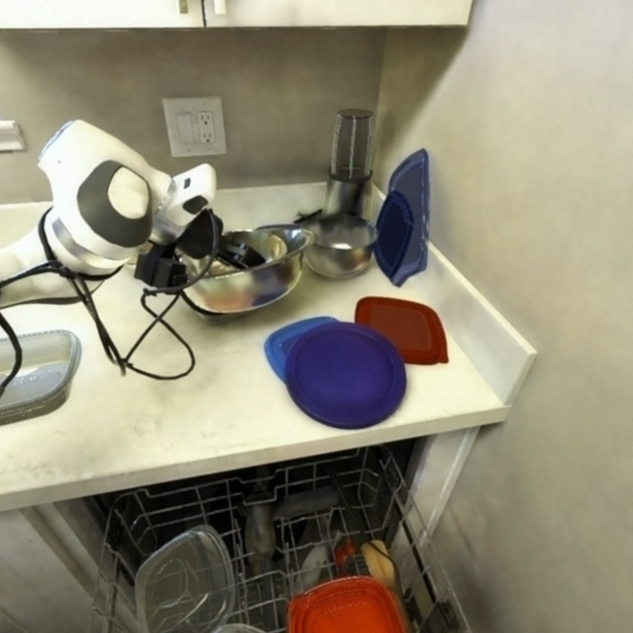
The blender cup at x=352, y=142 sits 821 millimeters from the camera.
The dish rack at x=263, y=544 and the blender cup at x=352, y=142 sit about 810 millimeters from each other.
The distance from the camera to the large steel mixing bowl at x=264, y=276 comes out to 603 millimeters.
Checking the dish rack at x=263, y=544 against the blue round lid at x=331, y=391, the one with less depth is the blue round lid.
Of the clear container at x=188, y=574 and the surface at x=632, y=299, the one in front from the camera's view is the surface at x=632, y=299.
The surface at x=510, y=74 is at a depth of 515 millimeters.
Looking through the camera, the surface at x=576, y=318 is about 488 millimeters away.
